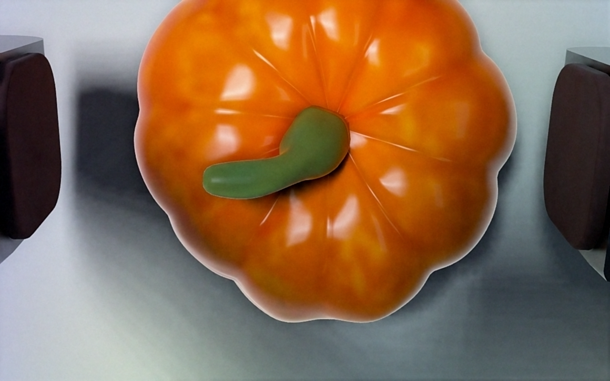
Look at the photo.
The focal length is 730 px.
Quick check: how far is pixel (113, 167) from the orange pumpkin at (330, 133)?
(A) 7.8cm (B) 16.4cm (C) 34.1cm
=> (A) 7.8cm
is pixel (277, 62) further away than 30cm from cam
(A) Yes (B) No
=> (B) No
Please report the distance between the lens and the orange pumpkin at (330, 133).
(A) 13.3cm (B) 21.8cm
=> (A) 13.3cm
What's the z-distance of pixel (528, 96) from the camera?
(A) 36.0cm (B) 18.9cm
=> (B) 18.9cm
Give me the depth of pixel (163, 180).
(A) 30.9cm (B) 14.4cm (C) 6.7cm
=> (B) 14.4cm
depth of pixel (63, 147)
(A) 18.9cm (B) 30.0cm
=> (A) 18.9cm
